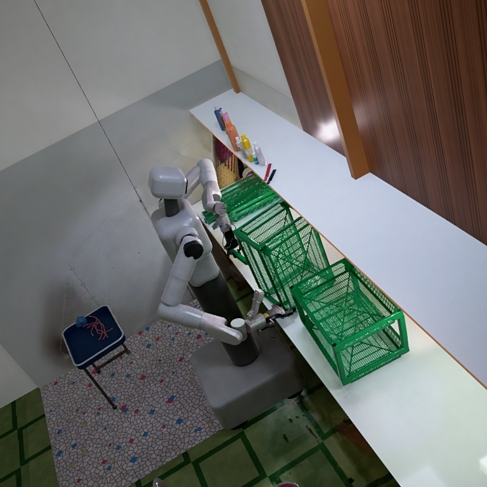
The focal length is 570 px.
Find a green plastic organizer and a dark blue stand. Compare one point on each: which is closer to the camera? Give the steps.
Green plastic organizer: pixel (403, 346), depth ≈ 210.4 cm
Dark blue stand: pixel (95, 333), depth ≈ 348.7 cm
Depths: 210.4 < 348.7
Answer: green plastic organizer
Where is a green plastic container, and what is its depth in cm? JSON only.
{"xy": [259, 205], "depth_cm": 326.8}
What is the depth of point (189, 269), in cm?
241.7
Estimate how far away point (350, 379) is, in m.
2.102
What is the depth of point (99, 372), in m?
3.815
